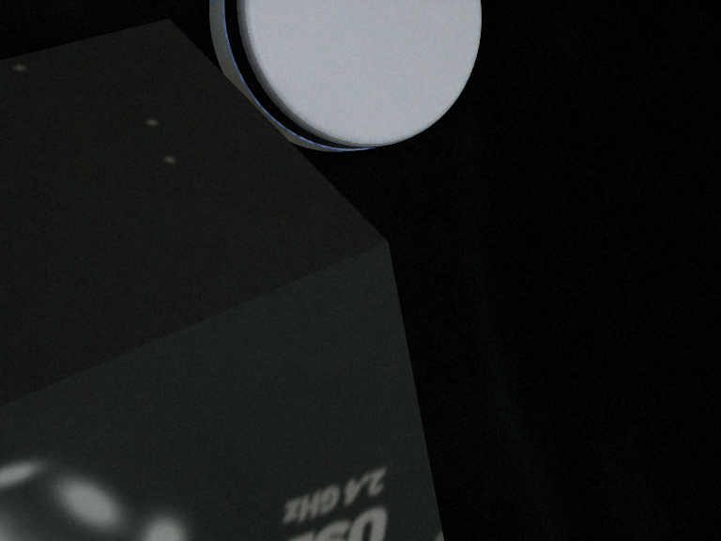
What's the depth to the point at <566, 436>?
455 mm.
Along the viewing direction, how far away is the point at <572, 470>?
456 mm.
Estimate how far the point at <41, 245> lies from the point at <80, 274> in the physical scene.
10 mm.
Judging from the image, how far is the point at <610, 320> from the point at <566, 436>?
39 mm.
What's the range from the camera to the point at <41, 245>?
285 mm.
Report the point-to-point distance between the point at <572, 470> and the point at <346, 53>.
155 mm.
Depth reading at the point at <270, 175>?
307 mm.
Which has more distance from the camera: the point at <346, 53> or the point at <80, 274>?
The point at <346, 53>.
